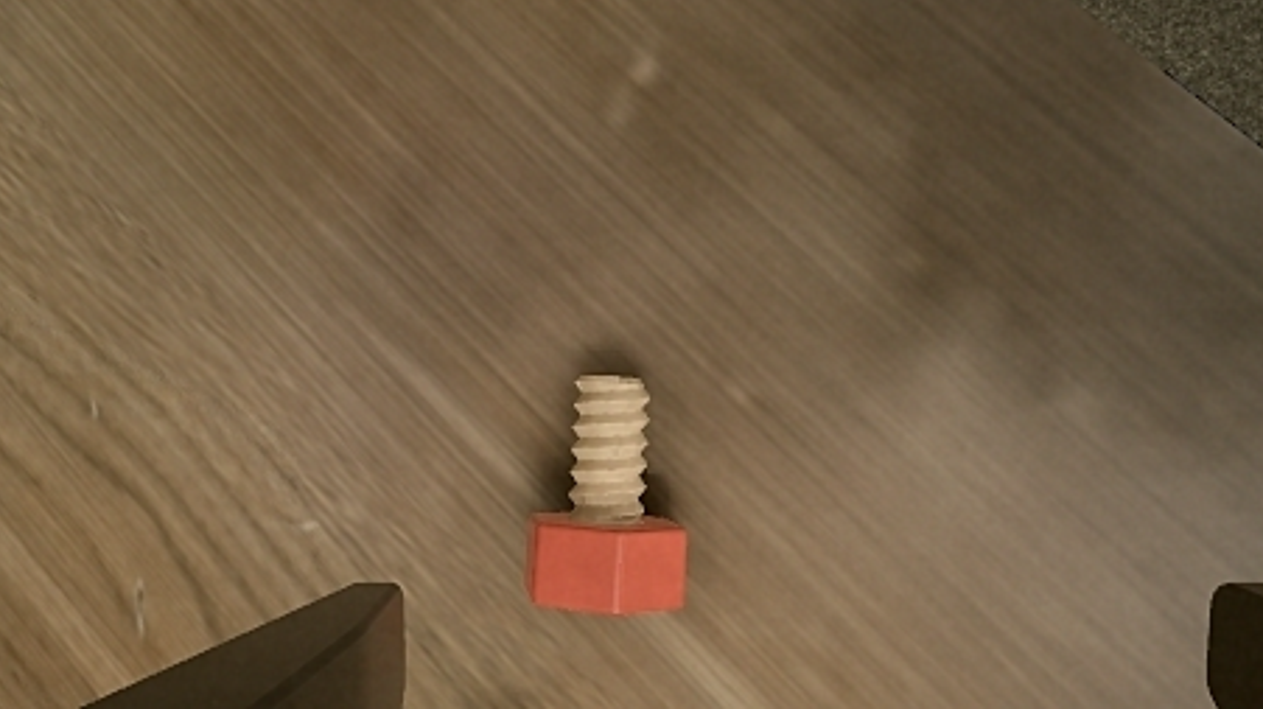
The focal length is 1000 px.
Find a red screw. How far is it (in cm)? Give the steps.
Pixel: (631, 575)
Edge pixels: (604, 376), (604, 613)
Apparent size = 613 - 376 = 237 px
Physical size: about 3.6 cm
Depth = focal length * physical size / apparent size = 1000 * 3.6 / 237 = 15.2 cm
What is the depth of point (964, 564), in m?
0.15
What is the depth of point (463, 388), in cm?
18.2
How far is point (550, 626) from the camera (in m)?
0.18
